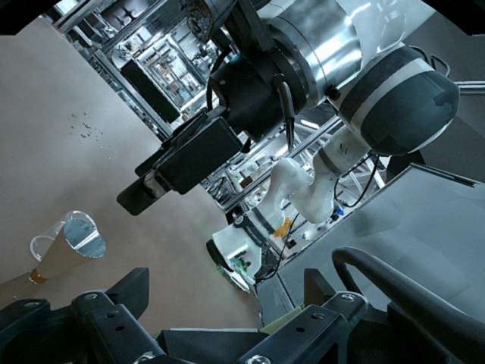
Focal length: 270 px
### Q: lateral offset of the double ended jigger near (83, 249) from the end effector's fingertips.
14.5 centimeters left

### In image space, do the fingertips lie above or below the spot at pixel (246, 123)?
below

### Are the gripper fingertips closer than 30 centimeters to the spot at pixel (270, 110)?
yep

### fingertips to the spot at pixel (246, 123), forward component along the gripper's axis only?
6.2 centimeters

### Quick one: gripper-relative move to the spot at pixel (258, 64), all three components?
2.1 centimeters right; 15.1 centimeters up; 5.8 centimeters forward

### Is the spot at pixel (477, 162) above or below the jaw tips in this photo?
above

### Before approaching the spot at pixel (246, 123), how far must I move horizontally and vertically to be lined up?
1.1 centimeters right; 10.5 centimeters up

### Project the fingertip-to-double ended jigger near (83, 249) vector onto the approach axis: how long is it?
9.8 centimeters

